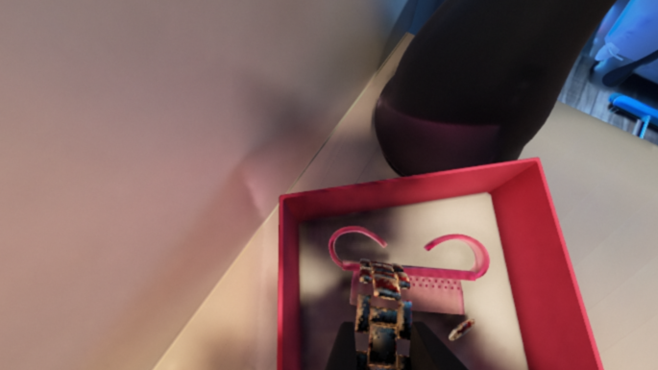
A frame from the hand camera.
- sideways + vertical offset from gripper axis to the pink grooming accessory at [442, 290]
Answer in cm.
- Right 3.2 cm / down 1.8 cm.
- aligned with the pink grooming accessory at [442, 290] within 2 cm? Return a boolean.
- False
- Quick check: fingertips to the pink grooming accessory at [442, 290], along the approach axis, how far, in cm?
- 4.0 cm.
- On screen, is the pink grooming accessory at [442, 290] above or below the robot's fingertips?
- Above.
